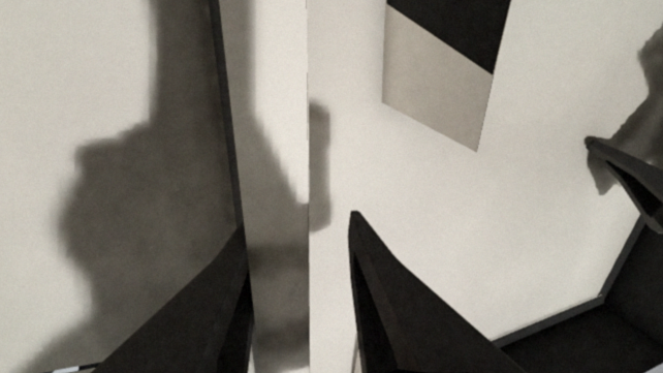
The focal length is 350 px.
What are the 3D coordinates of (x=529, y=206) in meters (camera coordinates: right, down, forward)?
(0.141, 0.014, 0.268)

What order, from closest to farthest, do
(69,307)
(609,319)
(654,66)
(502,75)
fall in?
(69,307) < (502,75) < (654,66) < (609,319)

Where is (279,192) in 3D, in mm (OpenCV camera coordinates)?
(-15, 2, 93)

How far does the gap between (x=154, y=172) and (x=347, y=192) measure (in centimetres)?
9.6

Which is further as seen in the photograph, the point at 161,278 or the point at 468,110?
the point at 161,278

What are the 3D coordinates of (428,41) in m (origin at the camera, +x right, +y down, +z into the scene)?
(0.035, -0.054, 0.133)

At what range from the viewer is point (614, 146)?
0.918ft

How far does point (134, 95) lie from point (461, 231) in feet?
0.700

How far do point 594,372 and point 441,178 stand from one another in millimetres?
275

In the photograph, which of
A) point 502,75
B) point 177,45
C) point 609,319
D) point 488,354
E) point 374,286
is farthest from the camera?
point 609,319

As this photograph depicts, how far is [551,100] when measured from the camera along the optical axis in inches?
8.88

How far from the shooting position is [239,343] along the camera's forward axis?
0.106 m

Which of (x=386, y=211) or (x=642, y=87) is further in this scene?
(x=642, y=87)

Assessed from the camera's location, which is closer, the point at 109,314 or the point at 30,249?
the point at 30,249

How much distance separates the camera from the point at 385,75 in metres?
0.163

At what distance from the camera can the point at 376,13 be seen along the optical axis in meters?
0.150

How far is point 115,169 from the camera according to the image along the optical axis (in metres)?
0.132

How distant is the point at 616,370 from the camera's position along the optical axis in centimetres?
34.7

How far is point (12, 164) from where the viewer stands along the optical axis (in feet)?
0.379

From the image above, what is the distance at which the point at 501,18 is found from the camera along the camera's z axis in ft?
0.340

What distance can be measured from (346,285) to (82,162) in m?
0.160

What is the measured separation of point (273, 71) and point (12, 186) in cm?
11.6

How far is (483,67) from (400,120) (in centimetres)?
6.9
